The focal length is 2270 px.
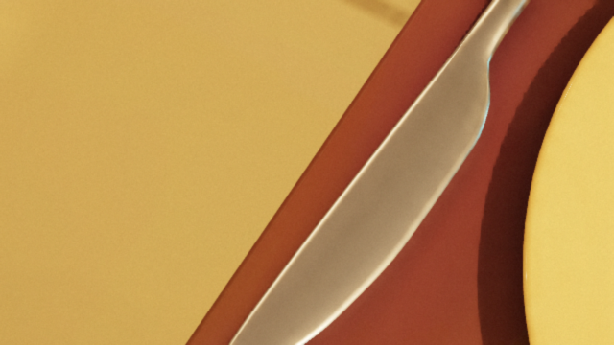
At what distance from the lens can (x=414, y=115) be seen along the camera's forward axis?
556mm

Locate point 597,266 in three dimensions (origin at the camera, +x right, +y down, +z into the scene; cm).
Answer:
(6.6, 2.2, 52.0)

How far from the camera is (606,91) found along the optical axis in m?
0.537

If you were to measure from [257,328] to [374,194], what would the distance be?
45 mm

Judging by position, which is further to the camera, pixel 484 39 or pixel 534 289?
pixel 484 39

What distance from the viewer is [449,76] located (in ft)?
1.840

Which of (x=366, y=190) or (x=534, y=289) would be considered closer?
(x=534, y=289)

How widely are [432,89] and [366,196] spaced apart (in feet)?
0.111

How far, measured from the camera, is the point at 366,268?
53.8 centimetres

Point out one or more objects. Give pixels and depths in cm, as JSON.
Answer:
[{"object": "silver knife", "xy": [405, 179], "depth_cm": 54.8}]

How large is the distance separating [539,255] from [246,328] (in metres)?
0.071

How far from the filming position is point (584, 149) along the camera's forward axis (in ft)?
1.740

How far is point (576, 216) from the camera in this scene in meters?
0.523

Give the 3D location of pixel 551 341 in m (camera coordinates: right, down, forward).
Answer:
(0.055, 0.038, 0.508)

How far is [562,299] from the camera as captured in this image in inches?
20.23

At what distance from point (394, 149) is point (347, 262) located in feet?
0.105

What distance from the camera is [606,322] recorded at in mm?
514
